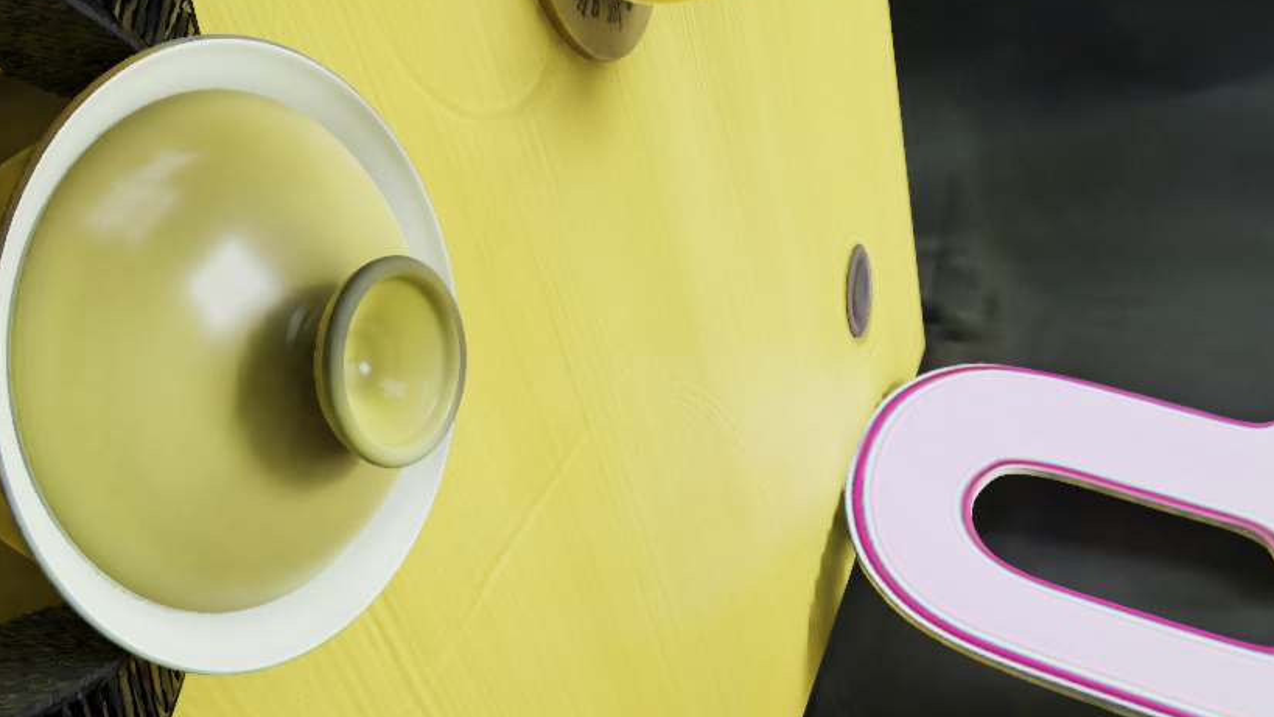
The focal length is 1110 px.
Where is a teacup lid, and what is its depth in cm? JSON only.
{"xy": [156, 412], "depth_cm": 14.0}
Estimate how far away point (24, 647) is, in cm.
15.0
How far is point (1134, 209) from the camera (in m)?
0.817
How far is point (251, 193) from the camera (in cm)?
15.0
